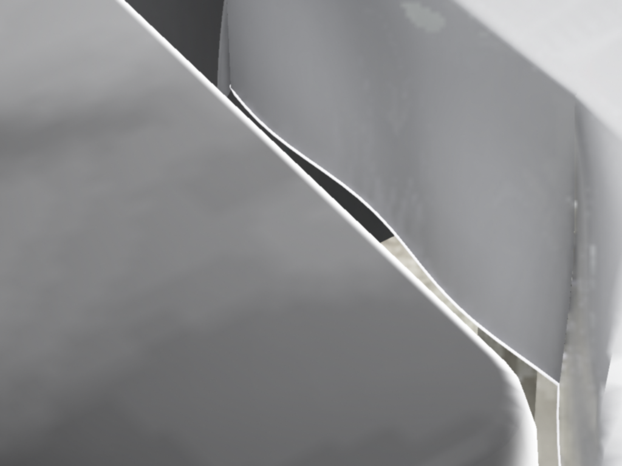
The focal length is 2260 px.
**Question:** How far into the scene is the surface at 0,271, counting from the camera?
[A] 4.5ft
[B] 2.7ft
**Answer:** [A]

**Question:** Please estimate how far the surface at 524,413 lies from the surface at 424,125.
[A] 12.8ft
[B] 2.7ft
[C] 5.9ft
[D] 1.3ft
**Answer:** [D]

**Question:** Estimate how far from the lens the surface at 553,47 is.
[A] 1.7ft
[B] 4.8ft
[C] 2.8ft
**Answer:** [B]

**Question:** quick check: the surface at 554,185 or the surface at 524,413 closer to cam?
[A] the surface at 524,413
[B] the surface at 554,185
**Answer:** [A]

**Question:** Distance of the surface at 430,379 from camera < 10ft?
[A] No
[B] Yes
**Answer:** [B]

